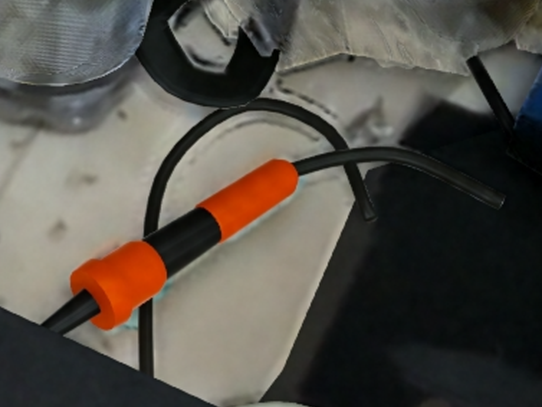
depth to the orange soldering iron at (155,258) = 92.5 centimeters.
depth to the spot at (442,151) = 101.3 centimeters.
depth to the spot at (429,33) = 103.7 centimeters.
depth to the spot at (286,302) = 96.0 centimeters.
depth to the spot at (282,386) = 93.2 centimeters.
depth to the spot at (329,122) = 102.1 centimeters.
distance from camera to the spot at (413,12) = 103.5 centimeters.
